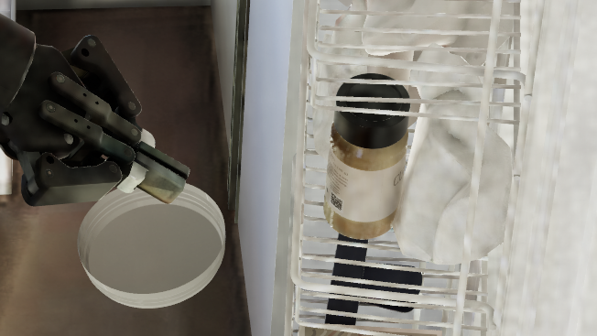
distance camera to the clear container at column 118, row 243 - 2.18 m
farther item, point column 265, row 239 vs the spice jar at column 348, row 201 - point column 265, row 239
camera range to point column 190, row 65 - 3.91 m
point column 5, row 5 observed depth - 3.56 m
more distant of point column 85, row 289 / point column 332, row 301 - point column 85, row 289
